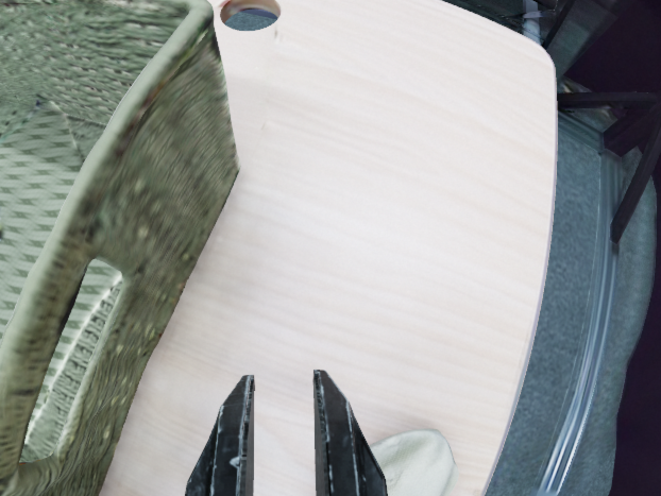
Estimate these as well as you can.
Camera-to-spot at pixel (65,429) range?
0.111 meters
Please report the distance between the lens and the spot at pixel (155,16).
0.118 meters
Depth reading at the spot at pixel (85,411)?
0.121 meters
